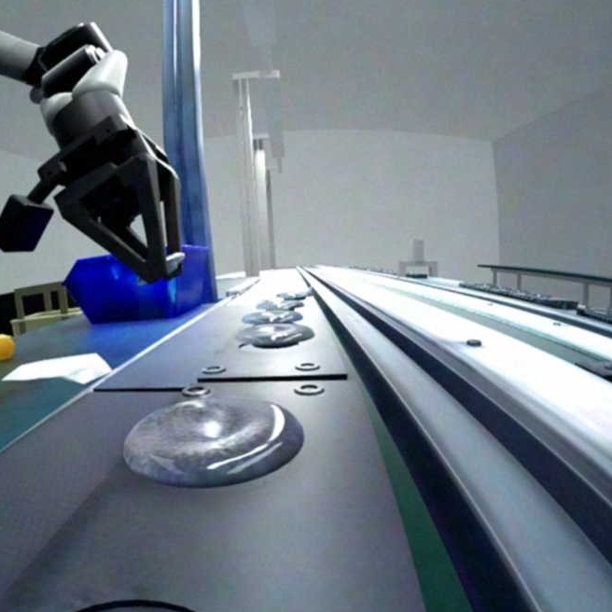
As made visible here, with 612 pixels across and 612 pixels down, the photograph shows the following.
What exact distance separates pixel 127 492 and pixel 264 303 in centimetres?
23.8

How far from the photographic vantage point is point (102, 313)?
1.349ft

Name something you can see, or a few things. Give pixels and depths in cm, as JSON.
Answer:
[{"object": "white wipe", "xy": [95, 368], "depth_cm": 20.6}, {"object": "clear lens", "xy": [219, 445], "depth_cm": 6.5}]

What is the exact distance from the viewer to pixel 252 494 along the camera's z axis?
0.061 metres

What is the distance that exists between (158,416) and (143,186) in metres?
0.176

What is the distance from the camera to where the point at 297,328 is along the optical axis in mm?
180

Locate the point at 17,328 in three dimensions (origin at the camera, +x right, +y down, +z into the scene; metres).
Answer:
(-0.610, 0.026, 0.654)

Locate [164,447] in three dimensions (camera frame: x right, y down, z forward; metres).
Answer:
(-0.026, 0.026, 0.063)

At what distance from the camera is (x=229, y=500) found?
0.193ft

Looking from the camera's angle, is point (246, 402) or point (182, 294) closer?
point (246, 402)

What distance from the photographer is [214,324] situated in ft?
0.899

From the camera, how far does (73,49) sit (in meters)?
0.248

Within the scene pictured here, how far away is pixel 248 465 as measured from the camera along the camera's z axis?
6.0 cm

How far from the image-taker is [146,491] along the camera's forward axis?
0.197ft

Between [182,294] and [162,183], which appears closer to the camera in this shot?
[162,183]

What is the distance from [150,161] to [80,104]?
3.03 inches

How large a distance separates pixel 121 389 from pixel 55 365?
0.131 metres

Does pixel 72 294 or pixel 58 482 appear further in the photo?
pixel 72 294
